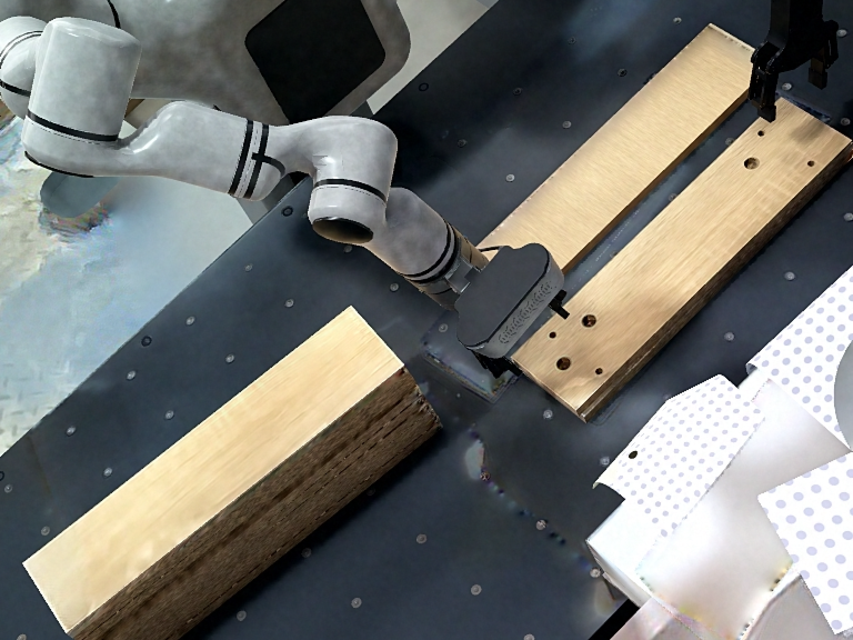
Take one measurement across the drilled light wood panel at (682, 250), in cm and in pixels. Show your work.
Actual size ≈ 37.7 cm
Edge pixels: (543, 387), (818, 118)
Size in pixels = sqrt((818 - 543)^2 + (387 - 118)^2) = 385 px
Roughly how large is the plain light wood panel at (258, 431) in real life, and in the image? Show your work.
Actual size ≈ 37.5 cm
Edge pixels: (46, 601), (379, 336)
Size in pixels = sqrt((379 - 46)^2 + (601 - 336)^2) = 426 px
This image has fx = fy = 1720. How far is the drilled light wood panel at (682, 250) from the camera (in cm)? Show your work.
Distance = focal length * actual size / size in pixels = 1720 * 37.7 / 385 = 168.4 cm
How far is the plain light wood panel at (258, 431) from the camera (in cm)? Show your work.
Distance = focal length * actual size / size in pixels = 1720 * 37.5 / 426 = 151.4 cm
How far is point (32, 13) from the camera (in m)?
1.434
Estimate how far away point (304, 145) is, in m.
1.273
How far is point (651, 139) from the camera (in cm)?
171.8
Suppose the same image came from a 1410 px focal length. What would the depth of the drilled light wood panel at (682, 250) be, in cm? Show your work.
Distance = focal length * actual size / size in pixels = 1410 * 37.7 / 385 = 138.1 cm
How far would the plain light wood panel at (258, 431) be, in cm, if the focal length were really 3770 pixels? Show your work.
Distance = focal length * actual size / size in pixels = 3770 * 37.5 / 426 = 331.9 cm
